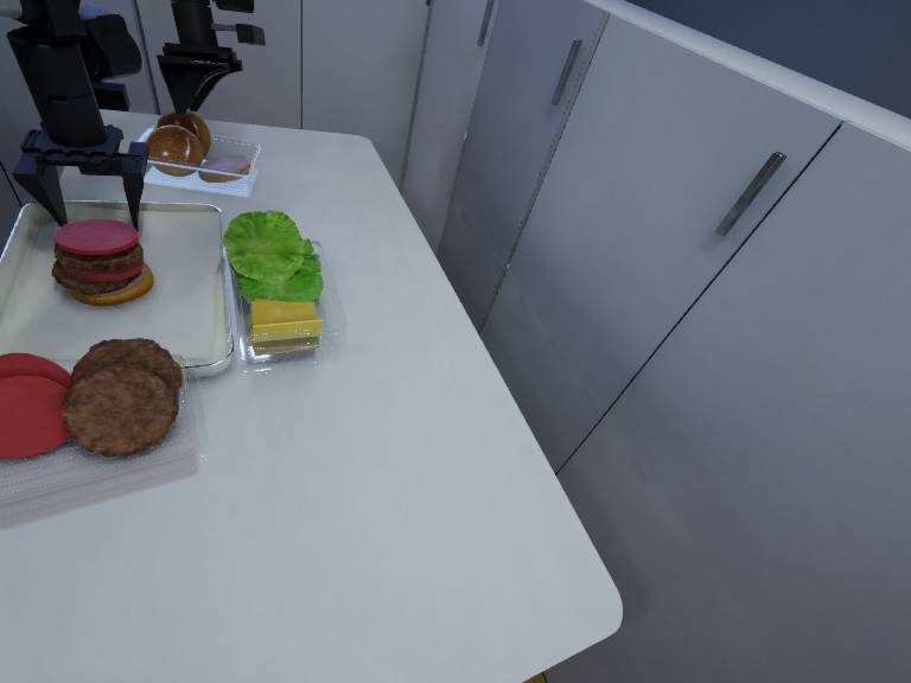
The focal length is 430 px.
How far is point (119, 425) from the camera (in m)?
0.44
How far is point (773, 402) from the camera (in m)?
0.55
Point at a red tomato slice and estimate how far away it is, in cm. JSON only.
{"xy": [93, 233], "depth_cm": 54.9}
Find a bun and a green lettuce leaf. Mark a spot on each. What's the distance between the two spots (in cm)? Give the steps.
Bun: at (121, 297), depth ≈ 56.5 cm
Green lettuce leaf: at (246, 236), depth ≈ 60.8 cm
Offset across the image ≈ 16.7 cm
Depth offset = 60.8 - 56.5 = 4.3 cm
Total distance = sqrt(offset across the image^2 + depth offset^2) = sqrt(16.7^2 + 4.3^2) = 17.2 cm
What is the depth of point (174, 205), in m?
0.72
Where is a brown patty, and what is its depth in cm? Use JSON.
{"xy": [109, 416], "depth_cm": 43.3}
